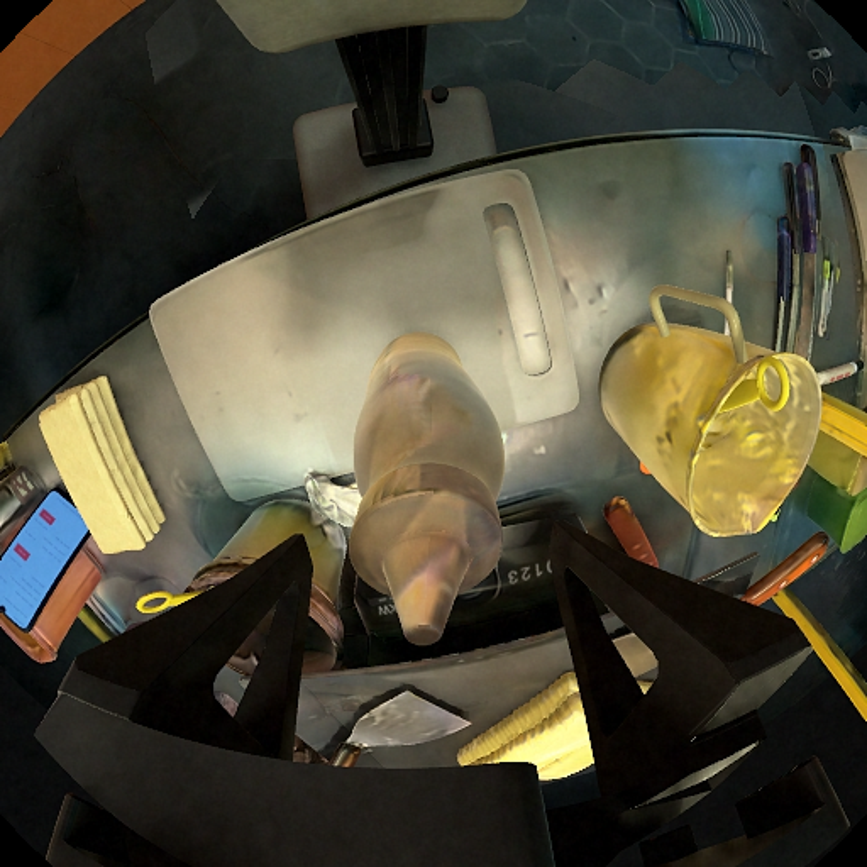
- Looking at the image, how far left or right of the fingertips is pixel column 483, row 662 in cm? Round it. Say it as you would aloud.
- Right four centimetres.
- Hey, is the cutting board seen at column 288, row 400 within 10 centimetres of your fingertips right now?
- No.
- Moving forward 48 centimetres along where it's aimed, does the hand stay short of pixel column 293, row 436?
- No.
